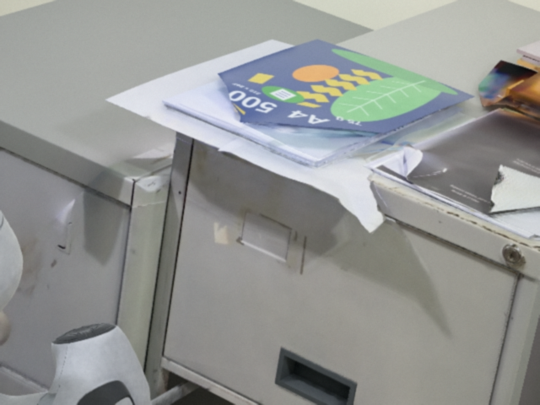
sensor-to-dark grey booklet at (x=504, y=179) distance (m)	1.98
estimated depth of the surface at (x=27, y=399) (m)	1.92
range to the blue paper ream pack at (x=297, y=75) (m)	2.22
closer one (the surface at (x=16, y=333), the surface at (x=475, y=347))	surface at (x=475, y=347)
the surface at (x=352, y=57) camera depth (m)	2.31
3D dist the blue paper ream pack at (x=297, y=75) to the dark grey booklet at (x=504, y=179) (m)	0.34
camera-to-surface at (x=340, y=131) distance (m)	2.11
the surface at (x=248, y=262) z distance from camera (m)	2.15
